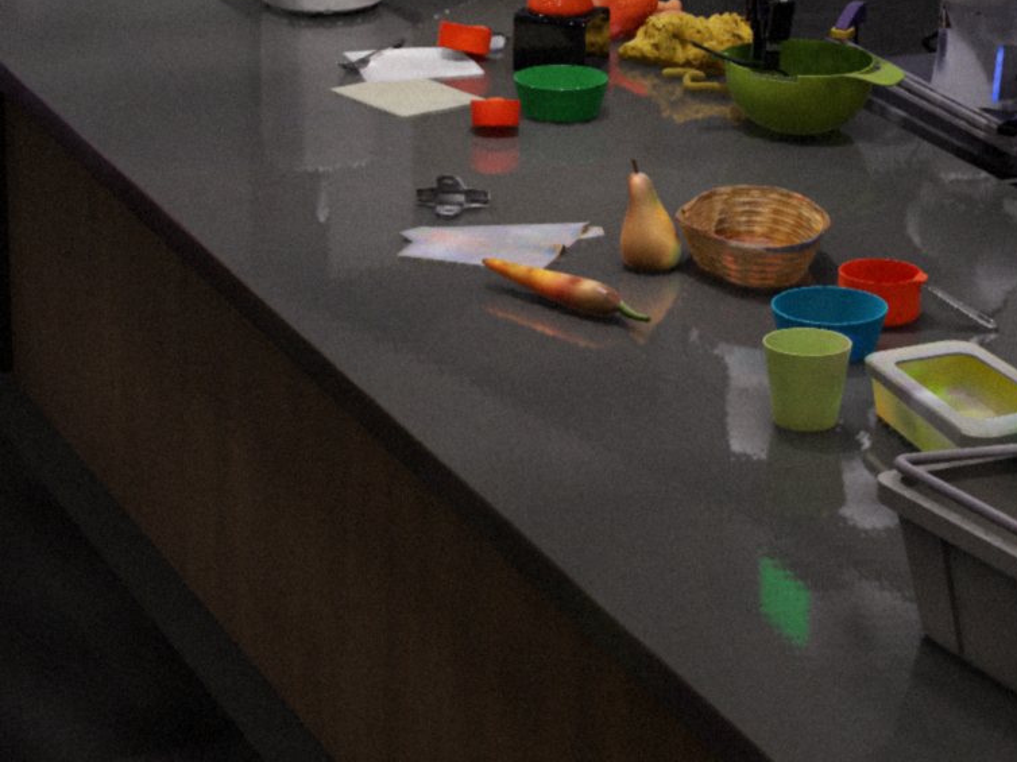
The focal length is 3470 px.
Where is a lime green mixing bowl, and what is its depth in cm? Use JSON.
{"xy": [819, 92], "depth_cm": 424.9}
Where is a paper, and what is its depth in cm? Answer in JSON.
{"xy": [432, 96], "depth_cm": 445.1}
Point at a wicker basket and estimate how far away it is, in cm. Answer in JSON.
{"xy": [749, 254], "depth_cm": 369.3}
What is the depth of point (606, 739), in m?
3.79
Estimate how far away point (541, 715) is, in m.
3.96
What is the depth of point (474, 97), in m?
4.45
